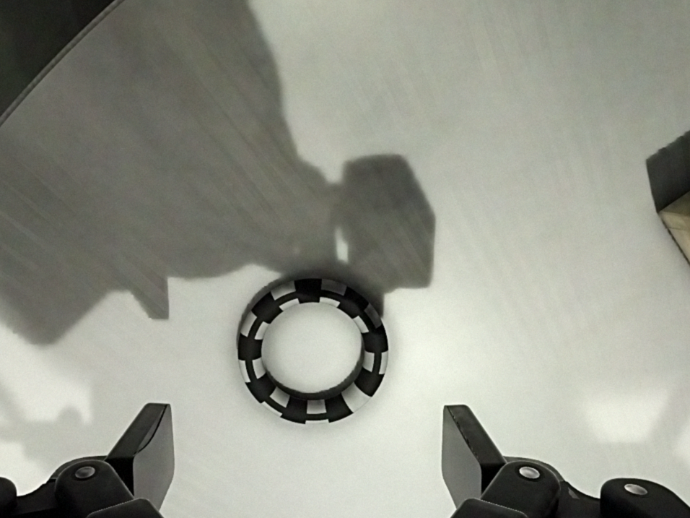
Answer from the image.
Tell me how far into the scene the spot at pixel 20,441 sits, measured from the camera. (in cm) 23.8
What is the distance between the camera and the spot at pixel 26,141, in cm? 21.9
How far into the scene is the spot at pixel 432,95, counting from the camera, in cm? 22.6
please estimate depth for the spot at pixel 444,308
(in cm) 24.0
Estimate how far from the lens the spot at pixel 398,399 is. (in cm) 24.5
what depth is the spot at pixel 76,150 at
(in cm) 22.1
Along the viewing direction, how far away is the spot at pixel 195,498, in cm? 24.7
